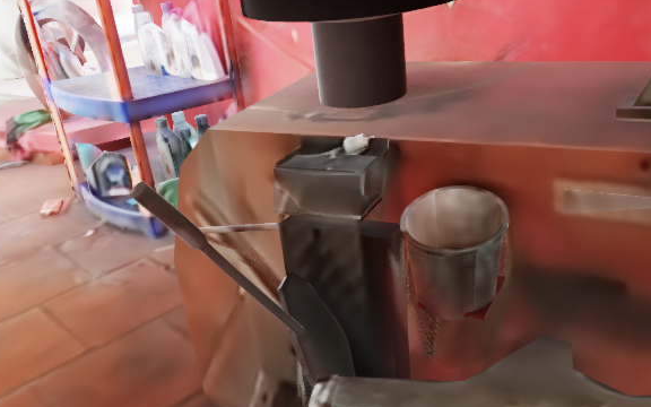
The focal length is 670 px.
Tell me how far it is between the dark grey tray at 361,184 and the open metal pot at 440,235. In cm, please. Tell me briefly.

About 12.9 cm.

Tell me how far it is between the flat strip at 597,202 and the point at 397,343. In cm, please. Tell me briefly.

About 32.4 cm.

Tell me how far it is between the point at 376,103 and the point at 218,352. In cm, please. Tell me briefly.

About 53.7 cm.

